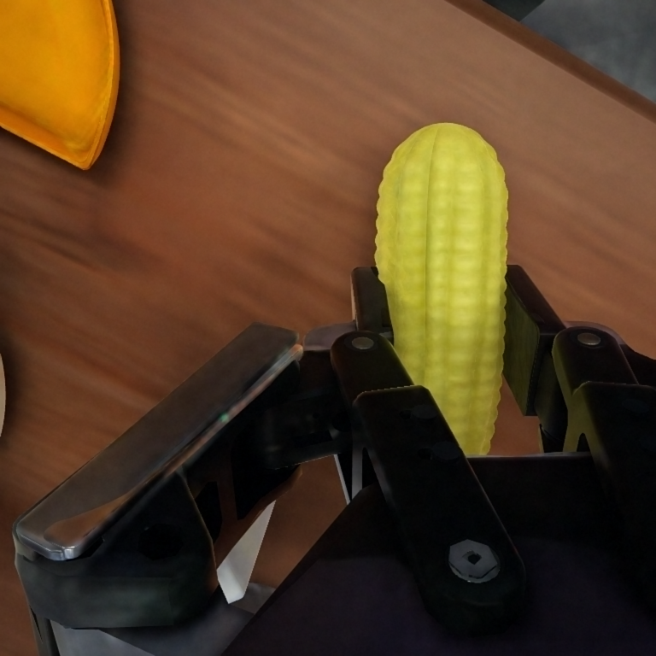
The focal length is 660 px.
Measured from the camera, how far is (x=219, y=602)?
0.084 metres

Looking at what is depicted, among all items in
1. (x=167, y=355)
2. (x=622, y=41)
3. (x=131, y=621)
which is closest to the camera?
(x=131, y=621)

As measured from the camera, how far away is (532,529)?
0.282 feet

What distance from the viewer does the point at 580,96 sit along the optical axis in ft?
0.616

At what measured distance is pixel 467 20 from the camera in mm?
183

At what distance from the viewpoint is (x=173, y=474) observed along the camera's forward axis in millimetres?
92

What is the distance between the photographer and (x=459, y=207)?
5.63 inches

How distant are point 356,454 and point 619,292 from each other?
129 mm

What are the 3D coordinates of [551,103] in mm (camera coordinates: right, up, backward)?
(64, 64, -188)

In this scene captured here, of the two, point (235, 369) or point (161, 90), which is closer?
point (235, 369)

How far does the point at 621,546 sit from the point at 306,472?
13.9 centimetres

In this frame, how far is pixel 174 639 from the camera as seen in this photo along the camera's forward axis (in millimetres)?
79

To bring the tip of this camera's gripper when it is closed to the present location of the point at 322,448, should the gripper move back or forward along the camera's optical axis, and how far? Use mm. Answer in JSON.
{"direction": "back", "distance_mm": 44}

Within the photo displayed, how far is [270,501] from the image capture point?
12.4cm

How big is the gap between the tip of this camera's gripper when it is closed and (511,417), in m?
0.061

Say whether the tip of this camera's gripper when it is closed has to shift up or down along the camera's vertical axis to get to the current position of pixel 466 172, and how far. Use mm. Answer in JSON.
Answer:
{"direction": "up", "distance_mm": 27}

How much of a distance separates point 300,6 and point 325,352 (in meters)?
0.107

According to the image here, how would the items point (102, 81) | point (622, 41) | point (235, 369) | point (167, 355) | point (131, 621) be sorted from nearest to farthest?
point (131, 621), point (235, 369), point (102, 81), point (167, 355), point (622, 41)

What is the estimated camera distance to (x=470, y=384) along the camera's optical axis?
153mm

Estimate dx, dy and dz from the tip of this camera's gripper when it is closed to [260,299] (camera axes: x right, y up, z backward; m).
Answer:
(-0.048, 0.001, -0.030)

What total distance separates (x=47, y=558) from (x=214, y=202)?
13.3cm

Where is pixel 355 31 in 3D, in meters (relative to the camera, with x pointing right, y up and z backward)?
(0.008, 0.083, -0.184)

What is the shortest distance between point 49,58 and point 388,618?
17.1 centimetres

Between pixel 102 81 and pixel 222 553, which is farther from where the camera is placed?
pixel 102 81

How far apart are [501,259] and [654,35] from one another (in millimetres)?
914

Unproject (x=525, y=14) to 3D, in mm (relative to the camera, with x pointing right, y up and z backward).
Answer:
(182, 290, -605)

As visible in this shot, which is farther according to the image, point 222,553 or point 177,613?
point 222,553
